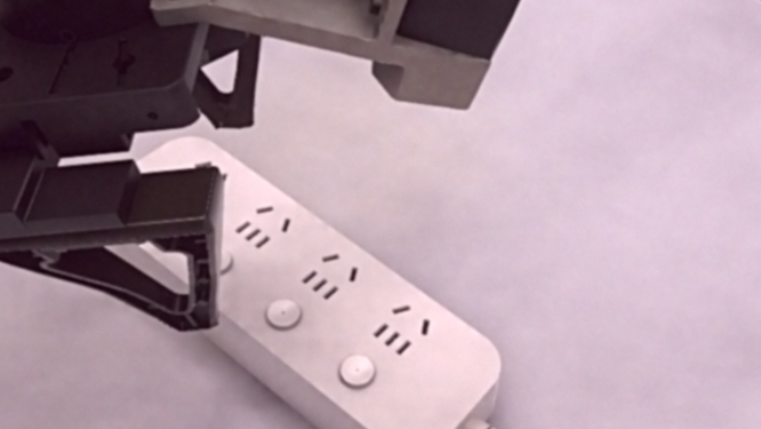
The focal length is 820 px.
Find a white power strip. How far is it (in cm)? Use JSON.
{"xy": [435, 391], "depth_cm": 33.8}
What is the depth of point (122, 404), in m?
0.351
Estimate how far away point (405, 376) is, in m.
0.341
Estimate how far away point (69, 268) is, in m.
0.228
